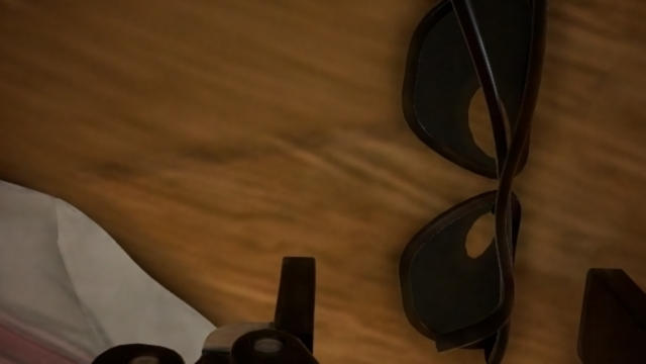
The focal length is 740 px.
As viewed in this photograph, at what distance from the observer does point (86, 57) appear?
0.710ft

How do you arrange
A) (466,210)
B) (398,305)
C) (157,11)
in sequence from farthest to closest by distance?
(398,305)
(466,210)
(157,11)

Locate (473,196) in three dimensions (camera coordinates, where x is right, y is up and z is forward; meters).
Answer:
(0.049, -0.005, 0.240)

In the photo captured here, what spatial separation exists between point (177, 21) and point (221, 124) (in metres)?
0.034

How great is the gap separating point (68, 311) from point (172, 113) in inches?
3.13

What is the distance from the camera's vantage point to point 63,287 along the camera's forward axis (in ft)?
0.816

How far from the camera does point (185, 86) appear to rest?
0.725ft

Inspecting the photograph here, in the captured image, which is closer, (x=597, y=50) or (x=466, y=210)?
(x=597, y=50)

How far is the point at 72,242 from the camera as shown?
0.800 ft

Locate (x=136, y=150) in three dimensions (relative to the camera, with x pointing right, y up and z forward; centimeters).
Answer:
(-5.8, 1.0, 23.2)

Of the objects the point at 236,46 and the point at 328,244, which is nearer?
the point at 236,46

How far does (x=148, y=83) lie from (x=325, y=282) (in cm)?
9.1

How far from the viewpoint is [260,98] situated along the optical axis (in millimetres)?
223

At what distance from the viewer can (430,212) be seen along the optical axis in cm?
24.3

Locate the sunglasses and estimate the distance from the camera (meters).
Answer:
(483, 50), 0.196 meters

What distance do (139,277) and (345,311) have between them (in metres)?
0.073

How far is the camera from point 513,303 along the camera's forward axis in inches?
9.15

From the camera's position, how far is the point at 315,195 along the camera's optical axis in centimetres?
24.0
